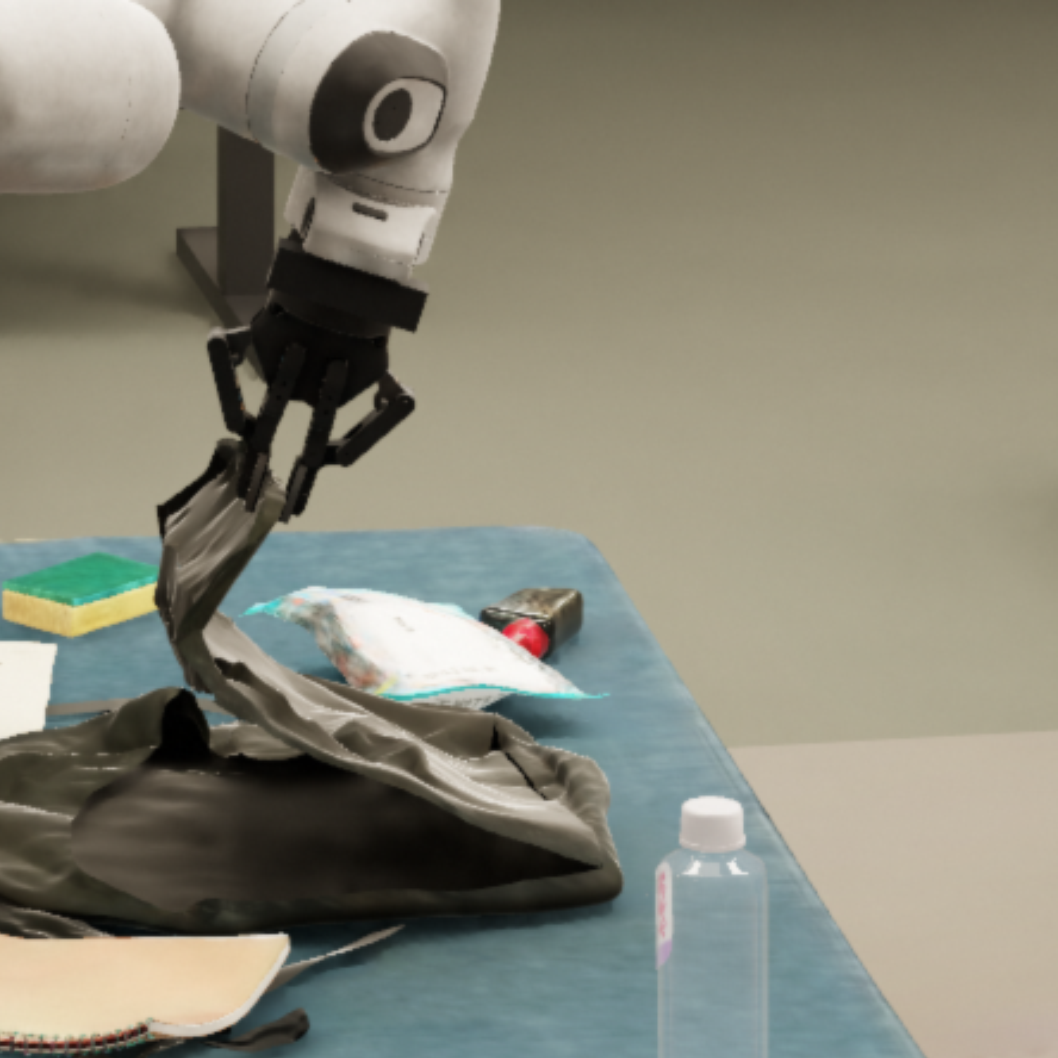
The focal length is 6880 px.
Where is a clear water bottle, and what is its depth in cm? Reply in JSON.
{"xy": [694, 1002], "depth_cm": 372.8}
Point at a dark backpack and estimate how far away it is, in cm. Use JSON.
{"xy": [318, 832], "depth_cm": 422.7}
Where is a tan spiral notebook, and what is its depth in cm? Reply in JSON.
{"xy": [132, 990], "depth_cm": 392.0}
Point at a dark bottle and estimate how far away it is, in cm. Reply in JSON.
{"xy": [565, 620], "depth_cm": 459.6}
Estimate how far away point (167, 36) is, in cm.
374.0
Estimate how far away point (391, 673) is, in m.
4.419
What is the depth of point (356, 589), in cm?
452.6
